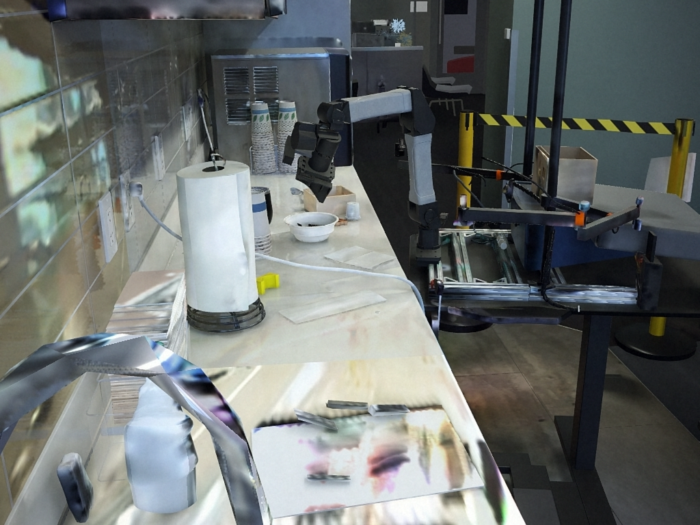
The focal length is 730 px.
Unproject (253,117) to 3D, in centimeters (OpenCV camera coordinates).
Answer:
(-37.2, -55.6, 280.9)

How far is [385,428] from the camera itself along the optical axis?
114.4cm

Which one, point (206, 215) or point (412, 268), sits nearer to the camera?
point (206, 215)

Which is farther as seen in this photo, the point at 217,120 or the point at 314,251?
the point at 217,120

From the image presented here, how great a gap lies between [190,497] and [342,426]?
10.73 inches

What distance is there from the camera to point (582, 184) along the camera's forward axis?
1913mm

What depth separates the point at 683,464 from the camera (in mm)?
2483

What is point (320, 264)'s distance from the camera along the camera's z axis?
1879mm

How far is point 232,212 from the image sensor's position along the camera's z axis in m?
1.415

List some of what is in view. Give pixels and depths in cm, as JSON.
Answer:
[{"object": "dark elongated block", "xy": [79, 485], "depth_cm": 93.4}, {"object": "paper towel roll", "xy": [204, 212], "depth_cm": 140.6}, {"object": "white bowl", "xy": [315, 235], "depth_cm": 202.5}, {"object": "flat board", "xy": [293, 482], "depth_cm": 101.7}, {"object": "paper sheet", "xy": [312, 314], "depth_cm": 157.2}]

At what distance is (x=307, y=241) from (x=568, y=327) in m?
1.937

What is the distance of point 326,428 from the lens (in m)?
1.146

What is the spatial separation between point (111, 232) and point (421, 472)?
69.1 cm

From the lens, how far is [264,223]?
191.3cm

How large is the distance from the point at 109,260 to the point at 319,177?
2.473ft

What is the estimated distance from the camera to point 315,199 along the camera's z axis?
2277 mm

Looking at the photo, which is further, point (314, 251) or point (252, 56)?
point (252, 56)

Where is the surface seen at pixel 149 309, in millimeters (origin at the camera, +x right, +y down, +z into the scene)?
(-315, 74, 1146)
